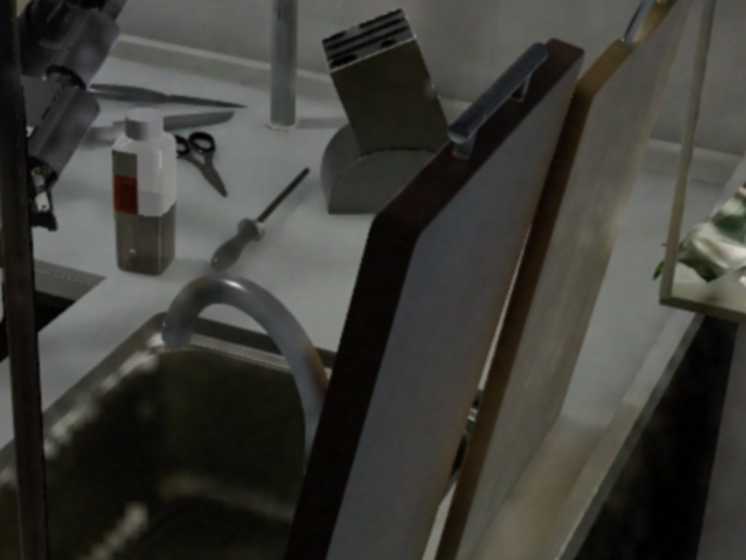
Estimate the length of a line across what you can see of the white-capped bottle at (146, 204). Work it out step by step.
Actual size ≈ 6.9 cm
Edge pixels: (114, 204), (176, 204)
Size in the image = 176 − 114 = 62 px
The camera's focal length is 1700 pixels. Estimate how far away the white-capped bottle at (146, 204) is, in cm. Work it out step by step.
Depth = focal length × actual size / size in the image = 1700 × 6.9 / 62 = 189.2 cm
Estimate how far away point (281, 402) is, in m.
1.77
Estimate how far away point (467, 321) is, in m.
1.10
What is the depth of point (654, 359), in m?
1.68
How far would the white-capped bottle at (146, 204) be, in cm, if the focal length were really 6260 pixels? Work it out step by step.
Depth = focal length × actual size / size in the image = 6260 × 6.9 / 62 = 696.7 cm
